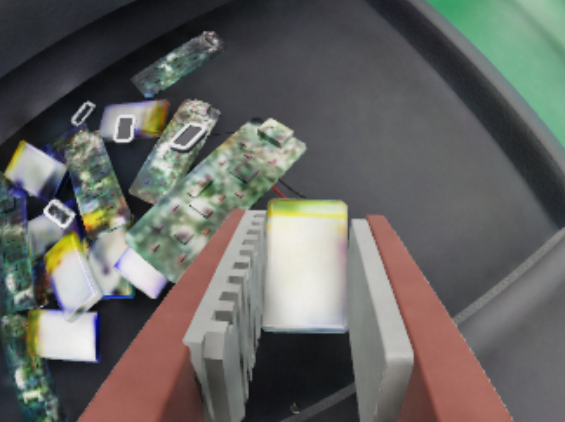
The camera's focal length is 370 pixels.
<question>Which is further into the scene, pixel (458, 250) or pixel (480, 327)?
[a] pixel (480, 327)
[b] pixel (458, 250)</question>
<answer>b</answer>
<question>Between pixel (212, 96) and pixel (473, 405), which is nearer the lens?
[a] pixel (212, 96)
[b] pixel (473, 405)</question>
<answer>b</answer>
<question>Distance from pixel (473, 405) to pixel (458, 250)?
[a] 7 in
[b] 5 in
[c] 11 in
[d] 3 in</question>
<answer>b</answer>
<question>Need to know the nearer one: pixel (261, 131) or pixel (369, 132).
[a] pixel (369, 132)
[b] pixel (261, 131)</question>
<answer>b</answer>
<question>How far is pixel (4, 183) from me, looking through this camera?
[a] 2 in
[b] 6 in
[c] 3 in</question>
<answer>b</answer>
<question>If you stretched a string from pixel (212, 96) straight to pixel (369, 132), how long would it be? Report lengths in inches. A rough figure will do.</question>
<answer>3 in</answer>
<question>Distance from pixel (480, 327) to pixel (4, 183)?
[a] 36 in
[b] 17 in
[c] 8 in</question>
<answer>c</answer>
